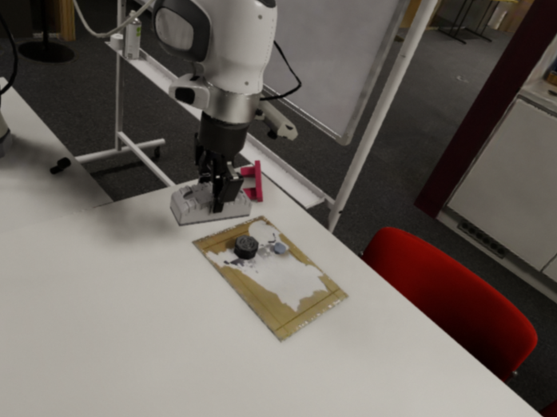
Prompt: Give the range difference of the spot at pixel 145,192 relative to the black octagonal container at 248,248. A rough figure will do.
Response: ~125 centimeters

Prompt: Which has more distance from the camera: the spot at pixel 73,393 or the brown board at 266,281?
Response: the brown board at 266,281

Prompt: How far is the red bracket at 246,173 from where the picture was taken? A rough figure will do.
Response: ~114 centimeters

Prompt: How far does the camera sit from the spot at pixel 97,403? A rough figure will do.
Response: ~61 centimeters

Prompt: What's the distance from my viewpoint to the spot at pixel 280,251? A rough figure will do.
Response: ~93 centimeters

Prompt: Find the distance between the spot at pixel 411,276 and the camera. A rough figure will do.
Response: ~111 centimeters

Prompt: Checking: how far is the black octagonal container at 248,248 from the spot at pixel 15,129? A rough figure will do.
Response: ~69 centimeters

